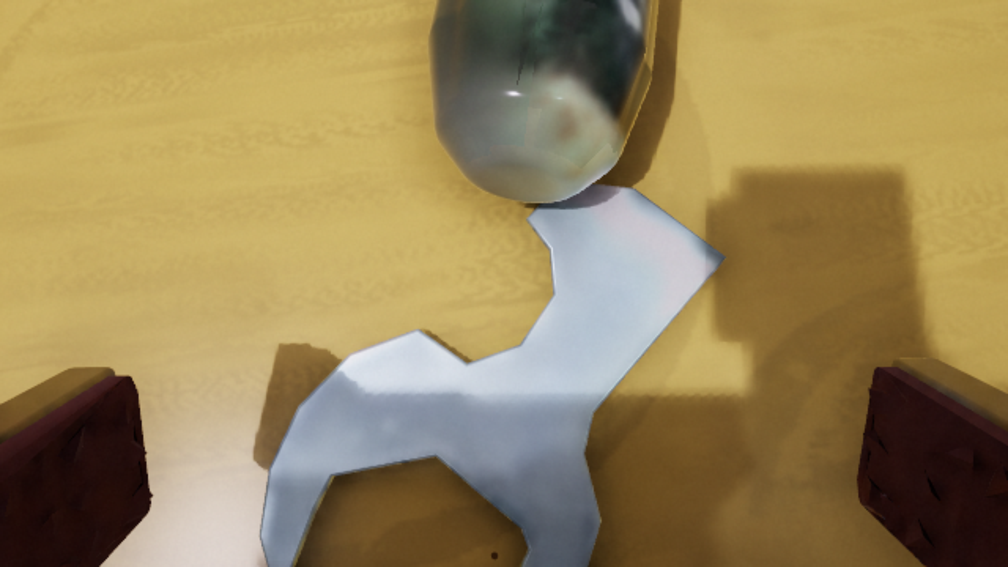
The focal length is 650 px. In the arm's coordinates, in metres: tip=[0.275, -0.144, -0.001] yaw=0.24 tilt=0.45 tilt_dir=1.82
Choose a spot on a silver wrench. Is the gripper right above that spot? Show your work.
Silver wrench: at (466, 415)
Where the gripper would land: (504, 435)
Offset right in the image ~ -0.007 m
Offset up in the image ~ 0.003 m
Image right, in the arm's axes = (cos(yaw), sin(yaw)) = (cos(0.24), sin(0.24)) = (0.971, 0.238)
Image up, in the arm's axes = (-sin(yaw), cos(yaw)) = (-0.238, 0.971)
Move = offset right * image right + offset up * image up = -0.007 * (0.971, 0.238) + 0.003 * (-0.238, 0.971) = (-0.008, 0.001) m
Target = tip + move = (0.275, -0.144) + (-0.008, 0.001) = (0.267, -0.143) m
Distance to move = sqrt((-0.008)**2 + 0.001**2) = 0.008 m
Lined up (within 0.02 m)? 0.008 < 0.02, so yes
